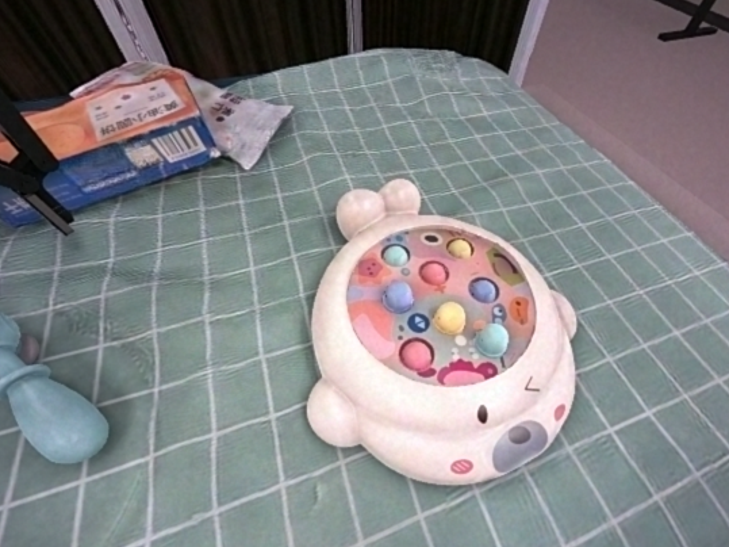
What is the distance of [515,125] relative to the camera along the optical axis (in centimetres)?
48.2

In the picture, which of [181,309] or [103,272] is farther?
[103,272]

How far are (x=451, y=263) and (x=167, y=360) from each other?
0.761ft

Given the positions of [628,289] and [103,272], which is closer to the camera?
[628,289]

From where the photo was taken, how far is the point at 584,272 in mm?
316

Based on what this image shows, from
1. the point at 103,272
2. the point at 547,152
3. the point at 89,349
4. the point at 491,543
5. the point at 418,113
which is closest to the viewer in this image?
the point at 491,543

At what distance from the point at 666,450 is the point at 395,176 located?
14.20 inches

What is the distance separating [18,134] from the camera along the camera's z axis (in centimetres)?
25.3

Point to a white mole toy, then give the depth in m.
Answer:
(472, 378), 0.211 m

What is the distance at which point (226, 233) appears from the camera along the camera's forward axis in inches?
14.35

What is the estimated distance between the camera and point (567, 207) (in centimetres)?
37.4

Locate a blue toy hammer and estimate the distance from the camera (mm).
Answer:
(64, 432), 227 mm

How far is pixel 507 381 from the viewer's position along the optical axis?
0.207 m

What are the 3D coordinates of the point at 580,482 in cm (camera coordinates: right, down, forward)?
(15.0, 14.3, 20.8)

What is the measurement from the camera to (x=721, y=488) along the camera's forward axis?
0.649 feet

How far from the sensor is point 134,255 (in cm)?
35.2

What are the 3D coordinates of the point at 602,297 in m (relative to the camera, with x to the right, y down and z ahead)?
(0.231, 0.022, 0.298)

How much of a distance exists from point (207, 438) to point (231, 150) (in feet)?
1.026
